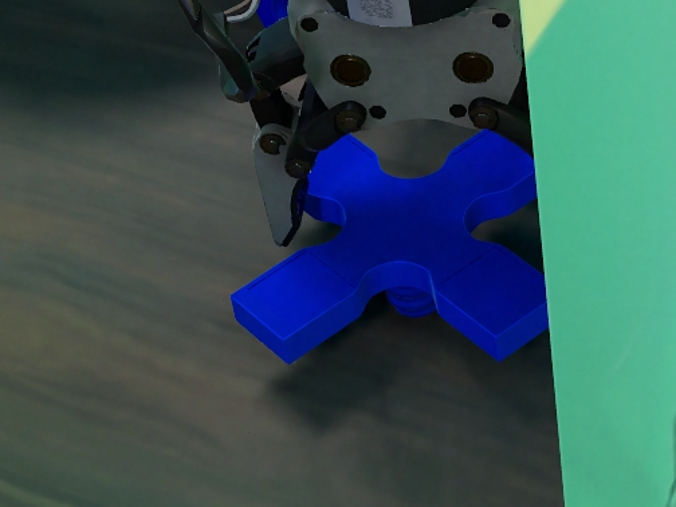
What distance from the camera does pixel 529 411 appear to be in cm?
81.5

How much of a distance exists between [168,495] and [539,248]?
164 millimetres

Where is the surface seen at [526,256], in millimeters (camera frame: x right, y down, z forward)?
(67, 1, 868)

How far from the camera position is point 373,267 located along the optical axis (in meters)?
0.818

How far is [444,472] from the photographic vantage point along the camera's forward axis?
80.1 cm

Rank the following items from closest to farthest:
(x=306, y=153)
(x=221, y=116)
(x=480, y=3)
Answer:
1. (x=480, y=3)
2. (x=306, y=153)
3. (x=221, y=116)

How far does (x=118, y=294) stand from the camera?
88.3 centimetres

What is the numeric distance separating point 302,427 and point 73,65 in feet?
0.751

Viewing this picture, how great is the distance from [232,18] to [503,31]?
83mm

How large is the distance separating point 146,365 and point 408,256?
0.105 metres

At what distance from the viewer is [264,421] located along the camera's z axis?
0.829 meters

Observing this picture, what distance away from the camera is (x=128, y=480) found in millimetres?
818

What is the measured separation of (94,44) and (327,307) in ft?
0.758

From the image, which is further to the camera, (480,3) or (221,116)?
(221,116)

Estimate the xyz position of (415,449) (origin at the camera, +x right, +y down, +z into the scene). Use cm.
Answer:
(2.6, 6.6, 81.0)

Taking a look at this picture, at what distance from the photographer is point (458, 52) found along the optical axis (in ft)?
2.474

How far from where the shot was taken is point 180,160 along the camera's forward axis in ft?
3.057

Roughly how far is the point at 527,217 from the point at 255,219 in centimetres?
10.2

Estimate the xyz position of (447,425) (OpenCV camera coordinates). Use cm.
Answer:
(3.7, 5.8, 81.6)

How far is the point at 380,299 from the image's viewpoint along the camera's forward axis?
0.863 metres

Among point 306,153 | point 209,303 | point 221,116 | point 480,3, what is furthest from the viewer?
point 221,116

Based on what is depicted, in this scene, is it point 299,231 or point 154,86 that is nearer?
point 299,231
